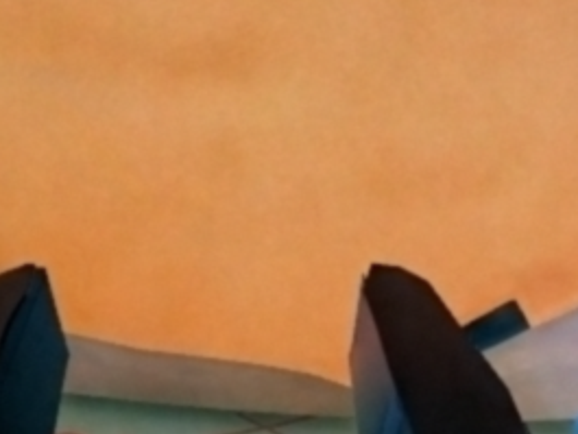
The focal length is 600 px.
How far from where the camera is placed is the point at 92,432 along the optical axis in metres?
0.232

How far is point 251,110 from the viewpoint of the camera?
16.9 cm

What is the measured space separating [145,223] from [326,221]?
0.059 meters

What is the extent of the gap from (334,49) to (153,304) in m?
0.110

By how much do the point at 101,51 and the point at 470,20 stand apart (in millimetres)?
103

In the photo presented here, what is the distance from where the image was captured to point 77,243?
190 mm

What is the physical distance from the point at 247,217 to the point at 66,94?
0.225ft

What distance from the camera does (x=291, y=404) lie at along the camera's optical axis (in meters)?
0.252

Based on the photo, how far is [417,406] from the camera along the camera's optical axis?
6.9 centimetres

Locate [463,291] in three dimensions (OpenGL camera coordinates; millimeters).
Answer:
(66, -28, -219)

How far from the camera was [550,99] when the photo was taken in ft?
0.574

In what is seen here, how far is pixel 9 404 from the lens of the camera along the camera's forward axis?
7.3 cm

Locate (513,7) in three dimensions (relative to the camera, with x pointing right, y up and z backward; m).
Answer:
(0.065, 0.061, -0.157)

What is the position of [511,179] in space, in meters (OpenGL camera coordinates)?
(0.075, 0.013, -0.191)

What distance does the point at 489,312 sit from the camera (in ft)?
0.735

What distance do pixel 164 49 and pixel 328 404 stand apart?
17.1 cm

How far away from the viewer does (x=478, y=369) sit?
0.075 meters
